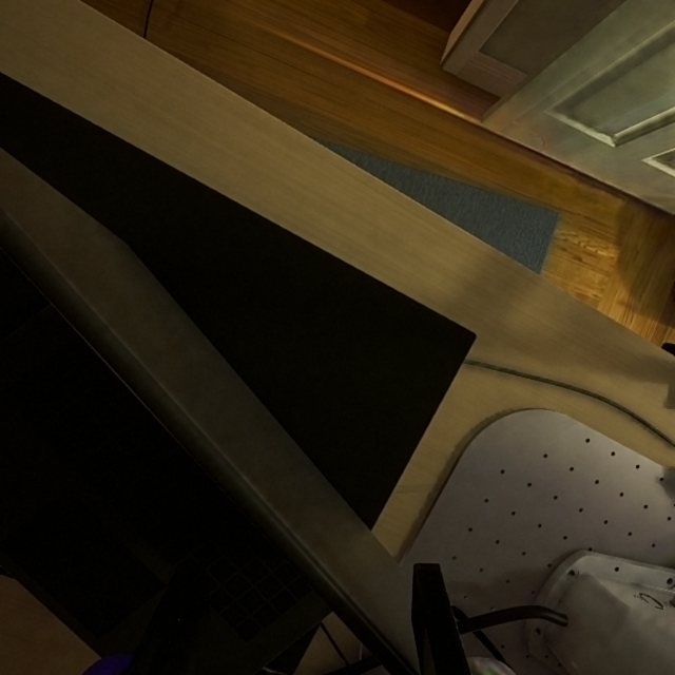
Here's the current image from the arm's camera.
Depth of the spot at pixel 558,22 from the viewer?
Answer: 1031 millimeters
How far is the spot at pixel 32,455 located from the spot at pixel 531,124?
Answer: 1463 millimeters
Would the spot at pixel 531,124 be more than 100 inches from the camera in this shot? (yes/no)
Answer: no
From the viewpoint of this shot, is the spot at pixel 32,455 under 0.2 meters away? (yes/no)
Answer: no
